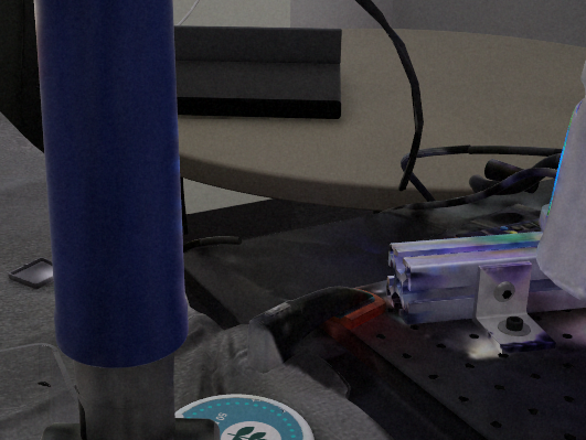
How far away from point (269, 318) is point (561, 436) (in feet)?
0.54

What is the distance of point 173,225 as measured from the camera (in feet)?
0.36

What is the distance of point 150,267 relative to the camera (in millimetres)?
107

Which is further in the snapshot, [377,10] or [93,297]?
[377,10]

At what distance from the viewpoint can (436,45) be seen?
1.60 meters

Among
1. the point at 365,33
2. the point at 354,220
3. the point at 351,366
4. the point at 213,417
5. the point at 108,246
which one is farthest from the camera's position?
the point at 365,33

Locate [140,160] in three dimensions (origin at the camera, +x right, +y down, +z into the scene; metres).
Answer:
(-0.017, -0.007, 0.102)

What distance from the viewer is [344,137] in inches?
42.21

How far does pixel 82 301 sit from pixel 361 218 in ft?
2.19

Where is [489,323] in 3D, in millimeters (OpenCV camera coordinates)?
(121, 64, 563)

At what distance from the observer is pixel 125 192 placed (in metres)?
0.10

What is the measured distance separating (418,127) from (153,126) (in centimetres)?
66.1

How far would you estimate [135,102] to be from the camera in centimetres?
9.9

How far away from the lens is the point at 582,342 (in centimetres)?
55.5

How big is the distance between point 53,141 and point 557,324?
20.32 inches

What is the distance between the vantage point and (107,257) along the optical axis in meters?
0.10

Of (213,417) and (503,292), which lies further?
(503,292)

